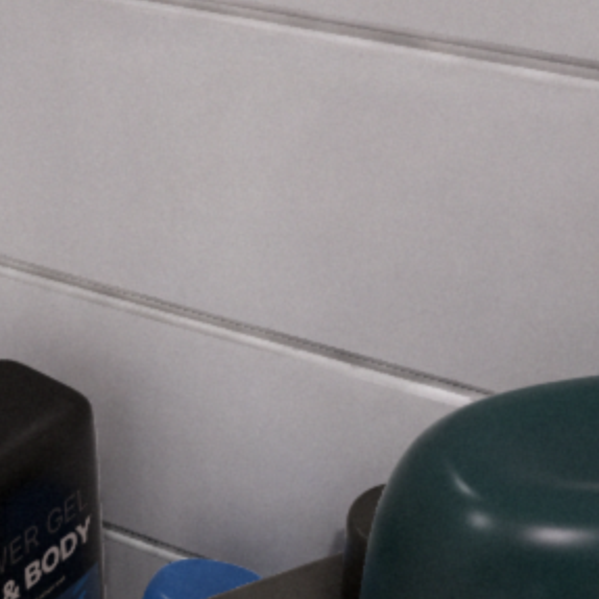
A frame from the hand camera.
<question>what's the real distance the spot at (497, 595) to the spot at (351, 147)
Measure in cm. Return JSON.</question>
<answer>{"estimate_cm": 11.5}</answer>
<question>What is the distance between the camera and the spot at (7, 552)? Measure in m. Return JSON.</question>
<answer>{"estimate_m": 0.290}</answer>
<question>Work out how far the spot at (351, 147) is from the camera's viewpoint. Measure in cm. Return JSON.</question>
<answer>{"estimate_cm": 27.2}</answer>
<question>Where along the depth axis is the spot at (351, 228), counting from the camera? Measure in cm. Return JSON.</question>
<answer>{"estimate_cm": 28.1}</answer>
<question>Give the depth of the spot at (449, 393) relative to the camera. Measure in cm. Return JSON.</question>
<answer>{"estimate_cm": 29.1}</answer>
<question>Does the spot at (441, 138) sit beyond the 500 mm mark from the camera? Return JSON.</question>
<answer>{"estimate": false}</answer>
